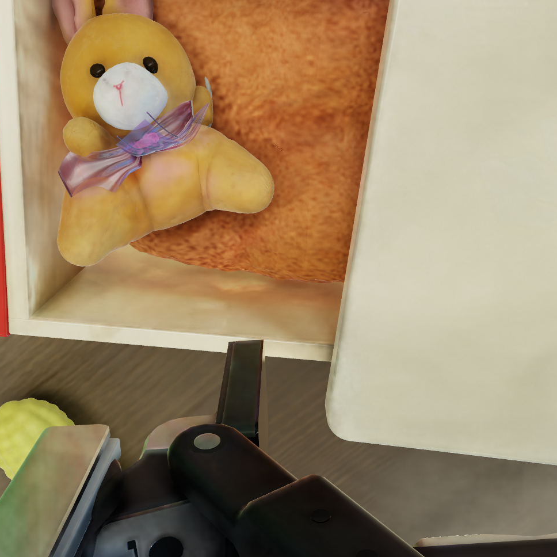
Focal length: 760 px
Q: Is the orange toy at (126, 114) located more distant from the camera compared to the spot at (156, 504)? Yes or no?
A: yes
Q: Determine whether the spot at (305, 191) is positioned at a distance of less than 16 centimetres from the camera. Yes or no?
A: no
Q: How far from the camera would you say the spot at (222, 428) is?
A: 4.7 inches
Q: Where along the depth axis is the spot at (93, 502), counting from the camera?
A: 4.1 inches
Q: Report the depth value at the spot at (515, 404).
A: 7.8 inches
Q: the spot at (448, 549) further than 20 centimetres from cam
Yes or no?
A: no
